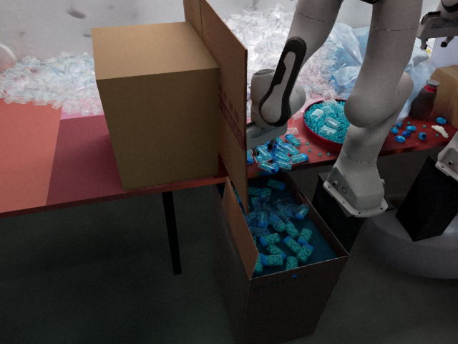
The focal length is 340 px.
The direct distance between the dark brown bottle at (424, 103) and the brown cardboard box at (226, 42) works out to 1.0 m.
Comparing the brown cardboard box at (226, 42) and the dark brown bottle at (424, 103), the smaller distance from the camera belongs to the brown cardboard box.
